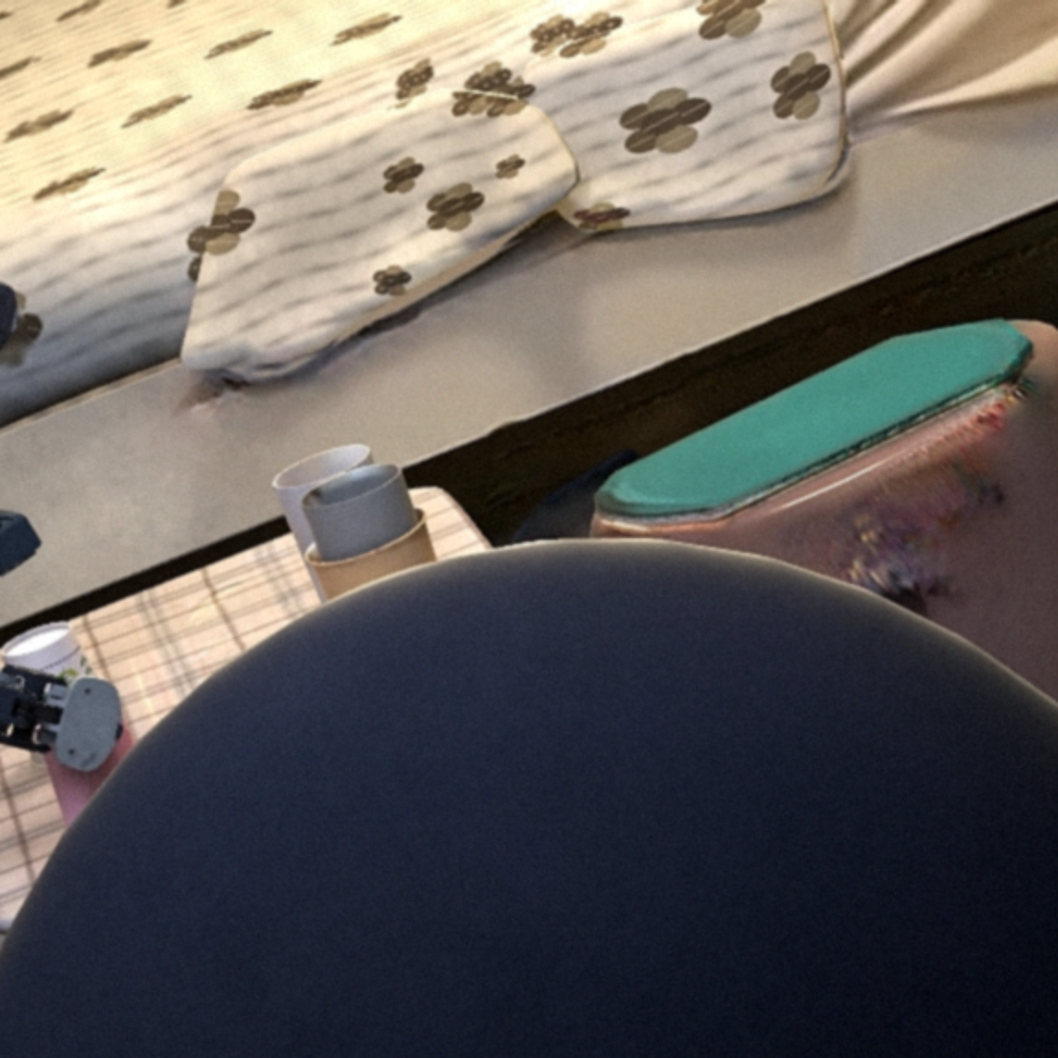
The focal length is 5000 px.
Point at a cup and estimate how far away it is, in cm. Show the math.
Location: (353, 496)
Opposite edges: (309, 528), (409, 495)
Span in pixels = √((409 - 309)² + (528 - 495)²) = 105 px
Physical span ≈ 7.1 cm
Depth = focal length × physical span / span in pixels = 5000 × 7.1 / 105 = 338.1 cm
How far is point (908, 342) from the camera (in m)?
3.840
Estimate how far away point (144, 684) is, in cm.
356.2
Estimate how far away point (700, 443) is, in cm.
378.2
